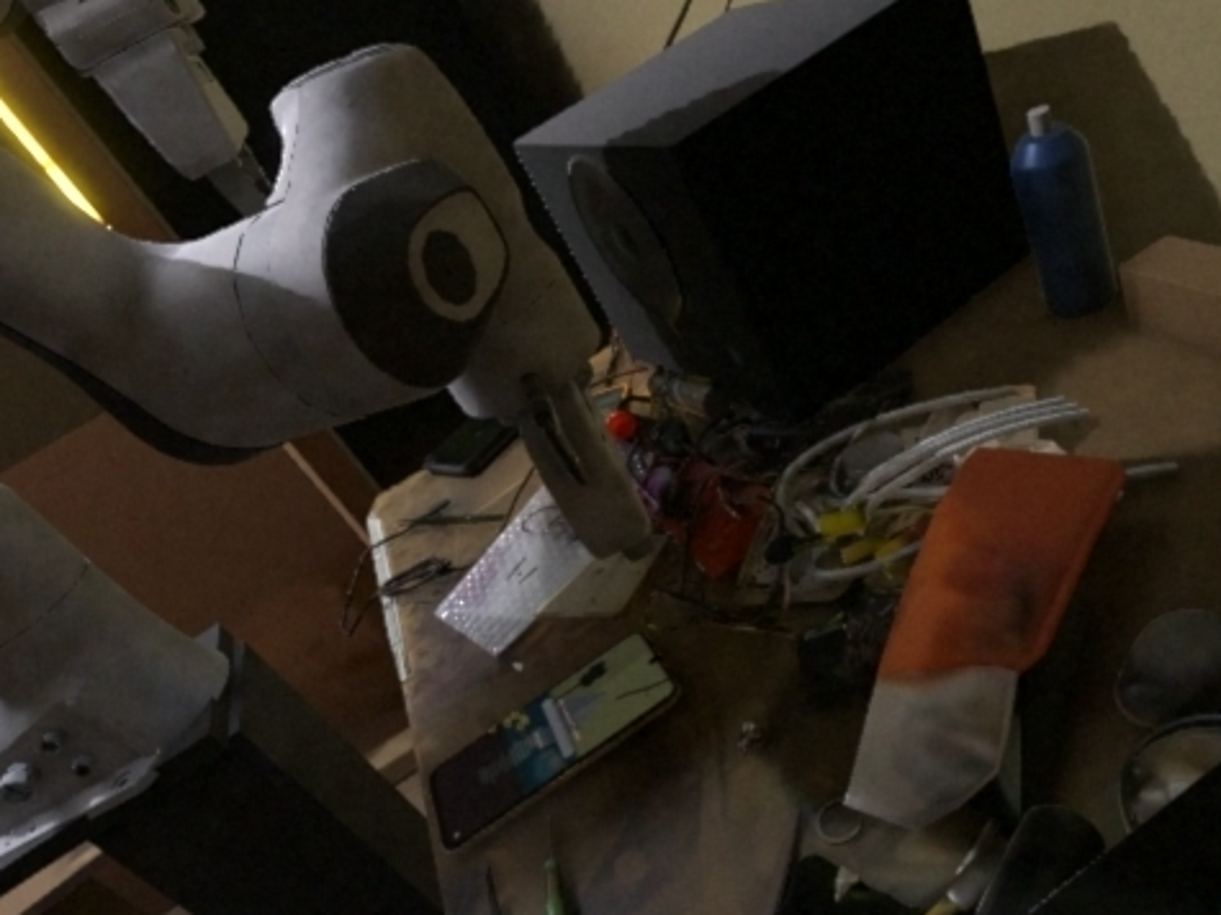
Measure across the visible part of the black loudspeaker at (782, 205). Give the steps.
Physical size ≈ 39.2 cm
Edges: (607, 311), (989, 82)
Size in pixels = sqrt((989 - 607)^2 + (311 - 82)^2) = 445 px
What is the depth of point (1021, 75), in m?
0.820
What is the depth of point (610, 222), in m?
0.770
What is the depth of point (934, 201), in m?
0.722
